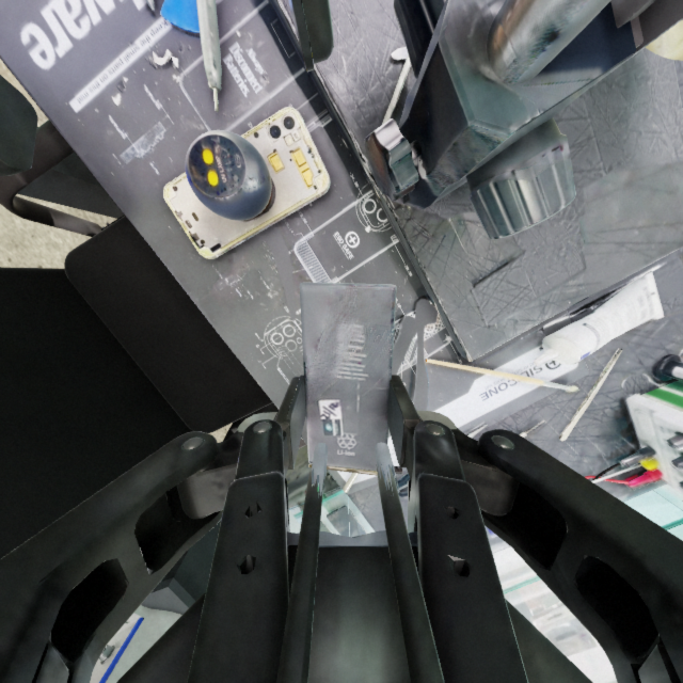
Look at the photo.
[request] Which has the larger depth value, the dark rounded uv lamp at (239, 179) or the white glue tube at (640, 303)?
[reply] white glue tube
[request] Which is closest to the camera between the dark grey phone battery at (362, 345) and the spot at (278, 95)?
[reply] dark grey phone battery at (362, 345)
[request] Please determine whether the spot at (3, 525) is closer to the camera than the spot at (146, 265). (Y/N)
[reply] Y.
